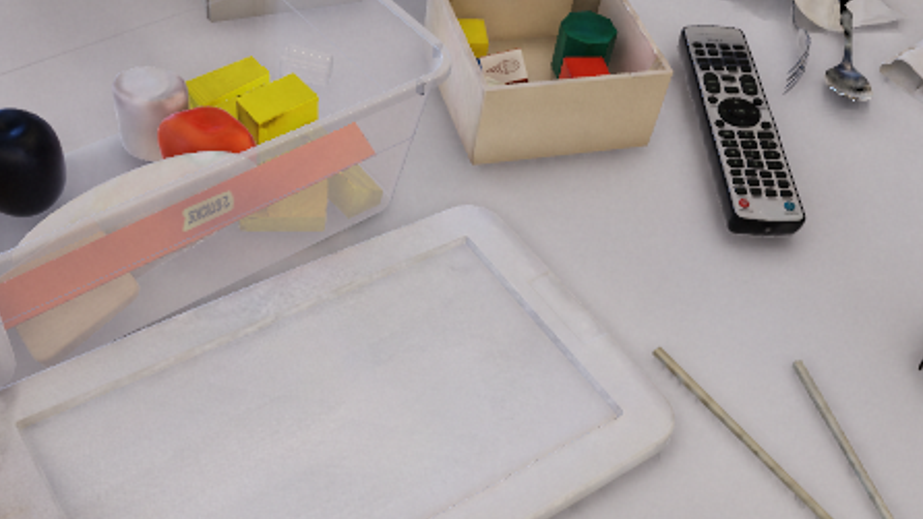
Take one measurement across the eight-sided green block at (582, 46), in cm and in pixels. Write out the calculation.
Physical span ≈ 4.0 cm
Endpoints: (556, 41), (611, 53)
Apparent span = √((611 − 556)² + (53 − 41)²) = 56 px
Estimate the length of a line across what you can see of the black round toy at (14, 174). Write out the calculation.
Physical span ≈ 6.3 cm
Endpoints: (14, 107), (14, 217)
Apparent span = 217 − 107 = 110 px
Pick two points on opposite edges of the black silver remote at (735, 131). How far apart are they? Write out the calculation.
Physical span ≈ 5.3 cm
Endpoints: (703, 140), (773, 121)
Apparent span = √((773 − 703)² + (140 − 121)²) = 73 px
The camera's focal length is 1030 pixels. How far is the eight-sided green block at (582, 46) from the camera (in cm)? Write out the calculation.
Depth = focal length × physical span / apparent span = 1030 × 4.0 / 56 = 73.6 cm
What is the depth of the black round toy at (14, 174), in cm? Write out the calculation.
Depth = focal length × physical span / apparent span = 1030 × 6.3 / 110 = 59.0 cm
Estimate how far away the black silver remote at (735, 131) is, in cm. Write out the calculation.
Depth = focal length × physical span / apparent span = 1030 × 5.3 / 73 = 74.8 cm
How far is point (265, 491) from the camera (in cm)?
51.7
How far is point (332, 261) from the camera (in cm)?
61.0
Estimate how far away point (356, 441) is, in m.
0.54
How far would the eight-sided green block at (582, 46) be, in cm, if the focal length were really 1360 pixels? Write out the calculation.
Depth = focal length × physical span / apparent span = 1360 × 4.0 / 56 = 97.1 cm
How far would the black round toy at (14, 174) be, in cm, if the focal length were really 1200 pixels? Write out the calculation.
Depth = focal length × physical span / apparent span = 1200 × 6.3 / 110 = 68.7 cm
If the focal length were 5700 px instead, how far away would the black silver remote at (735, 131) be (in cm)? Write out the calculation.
Depth = focal length × physical span / apparent span = 5700 × 5.3 / 73 = 413.8 cm
